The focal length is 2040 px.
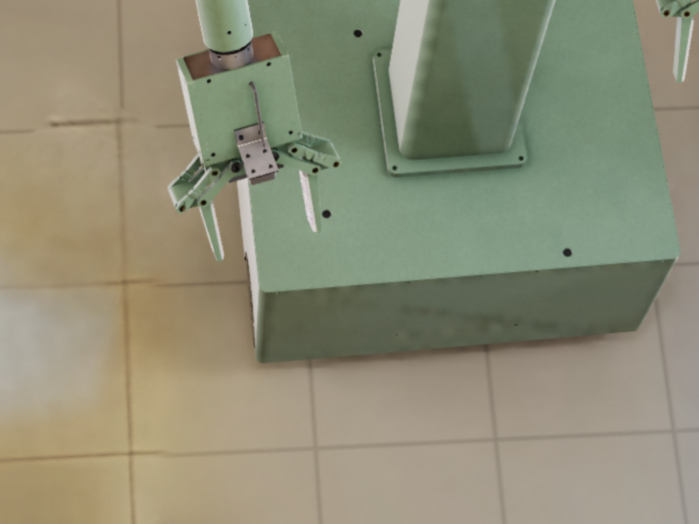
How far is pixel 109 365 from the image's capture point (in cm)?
283.6

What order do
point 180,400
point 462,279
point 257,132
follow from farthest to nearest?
point 180,400, point 462,279, point 257,132

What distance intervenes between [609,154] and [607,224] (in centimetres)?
10.0

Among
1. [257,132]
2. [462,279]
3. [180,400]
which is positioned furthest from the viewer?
[180,400]

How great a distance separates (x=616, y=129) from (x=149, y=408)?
0.745 m

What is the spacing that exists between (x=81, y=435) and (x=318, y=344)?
13.93 inches

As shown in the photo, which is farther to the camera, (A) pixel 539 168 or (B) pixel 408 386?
(B) pixel 408 386

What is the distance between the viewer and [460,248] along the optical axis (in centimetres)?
258.0

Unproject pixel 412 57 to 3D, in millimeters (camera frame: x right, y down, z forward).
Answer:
(75, -243, 2427)

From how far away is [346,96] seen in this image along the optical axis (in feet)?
8.704

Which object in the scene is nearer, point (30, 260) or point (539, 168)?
point (539, 168)

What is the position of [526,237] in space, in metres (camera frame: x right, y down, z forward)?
(0.225, -0.031, 2.592)

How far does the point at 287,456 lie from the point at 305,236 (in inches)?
14.85

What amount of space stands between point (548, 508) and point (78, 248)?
2.483ft

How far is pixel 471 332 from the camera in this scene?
276.4 cm

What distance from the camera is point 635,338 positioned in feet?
9.512

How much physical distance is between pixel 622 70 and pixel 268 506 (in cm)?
75.5

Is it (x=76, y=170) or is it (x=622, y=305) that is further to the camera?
(x=76, y=170)

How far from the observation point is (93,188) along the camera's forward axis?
293.8 centimetres

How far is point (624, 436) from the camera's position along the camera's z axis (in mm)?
2842

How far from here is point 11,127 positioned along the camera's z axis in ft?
9.733

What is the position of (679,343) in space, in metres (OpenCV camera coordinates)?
(0.469, 0.116, 2.900)

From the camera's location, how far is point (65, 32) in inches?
119.37
